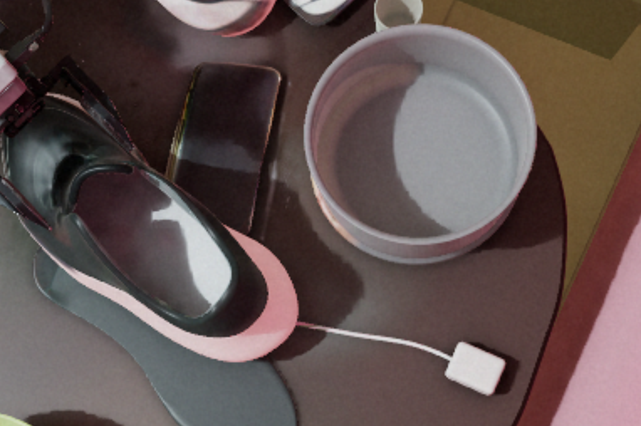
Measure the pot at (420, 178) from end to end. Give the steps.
Actual size: about 19.2 cm
Edges: (362, 250), (471, 33)
Apparent size = sqrt((471 - 362)^2 + (250 - 33)^2) = 243 px
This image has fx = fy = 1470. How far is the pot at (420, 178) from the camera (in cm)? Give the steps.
Distance from the camera = focal length * actual size / apparent size = 1470 * 19.2 / 243 = 116.1 cm
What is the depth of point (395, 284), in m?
1.190
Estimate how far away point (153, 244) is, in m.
1.179
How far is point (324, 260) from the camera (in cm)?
120.1
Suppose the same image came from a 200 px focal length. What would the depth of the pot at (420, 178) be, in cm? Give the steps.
Distance from the camera = focal length * actual size / apparent size = 200 * 19.2 / 243 = 15.8 cm
